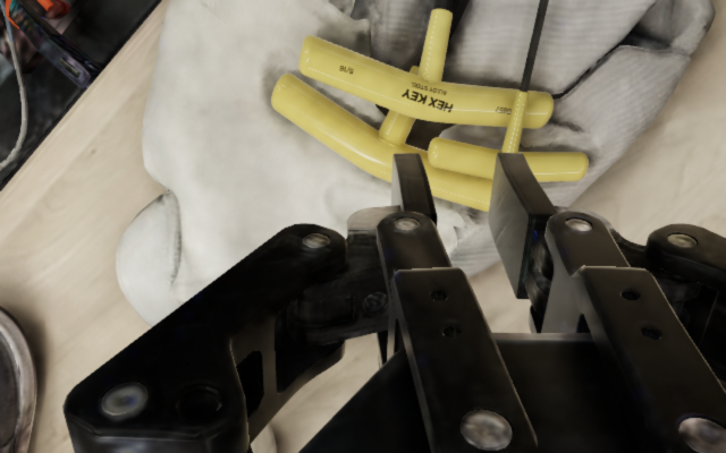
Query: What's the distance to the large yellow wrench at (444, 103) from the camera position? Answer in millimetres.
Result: 300
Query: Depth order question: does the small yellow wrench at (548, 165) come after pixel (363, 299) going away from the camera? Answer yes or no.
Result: yes
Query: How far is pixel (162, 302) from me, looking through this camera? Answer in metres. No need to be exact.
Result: 0.36
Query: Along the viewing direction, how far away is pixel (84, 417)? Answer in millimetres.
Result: 79
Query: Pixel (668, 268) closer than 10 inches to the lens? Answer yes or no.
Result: yes
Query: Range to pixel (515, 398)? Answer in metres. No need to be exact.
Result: 0.08
